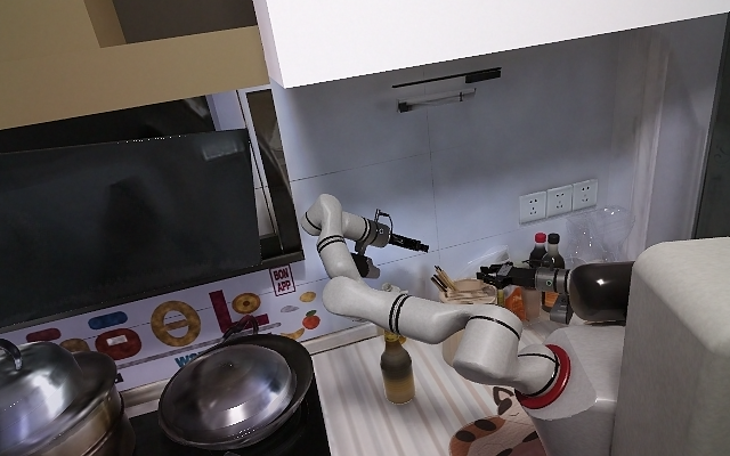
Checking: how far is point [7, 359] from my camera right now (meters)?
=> 0.933
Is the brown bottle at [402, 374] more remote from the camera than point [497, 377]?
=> Yes.
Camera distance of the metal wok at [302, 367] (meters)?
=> 1.116
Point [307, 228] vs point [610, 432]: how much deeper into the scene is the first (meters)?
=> 0.321
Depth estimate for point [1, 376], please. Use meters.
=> 0.886
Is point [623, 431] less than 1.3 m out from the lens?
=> Yes.
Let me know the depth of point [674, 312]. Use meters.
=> 0.414
